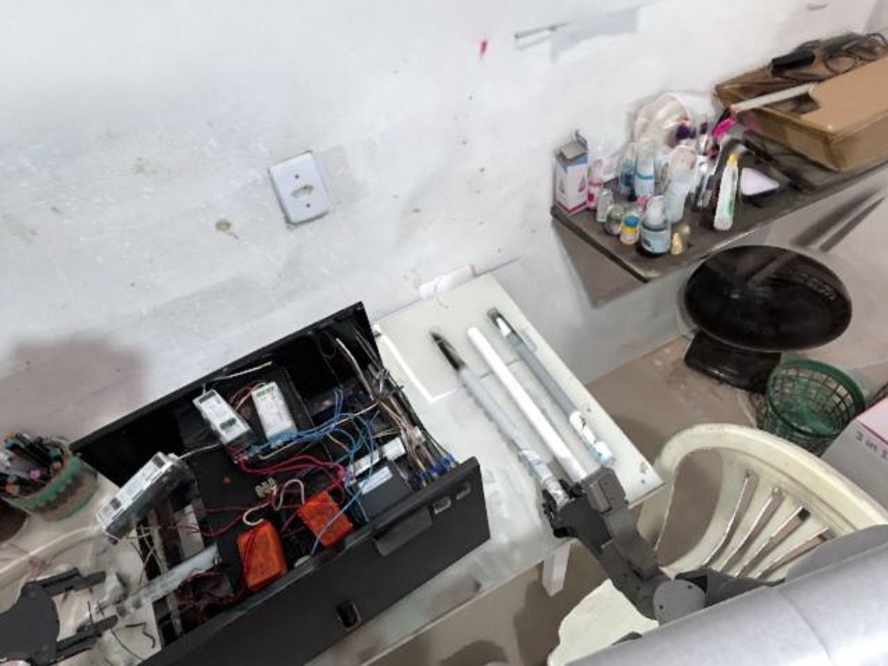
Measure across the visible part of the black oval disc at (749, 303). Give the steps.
Real size ≈ 36.1 cm
Opposite edges: (711, 255), (788, 352)
Size in the image = √((788 - 711)² + (352 - 255)²) = 124 px
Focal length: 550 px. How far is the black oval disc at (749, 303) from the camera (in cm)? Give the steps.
Depth = focal length × real size / size in the image = 550 × 36.1 / 124 = 160.1 cm
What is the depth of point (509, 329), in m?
1.10
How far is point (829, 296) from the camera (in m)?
1.42
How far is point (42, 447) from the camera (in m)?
0.91
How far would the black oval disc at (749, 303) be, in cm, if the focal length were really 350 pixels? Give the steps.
Depth = focal length × real size / size in the image = 350 × 36.1 / 124 = 101.9 cm
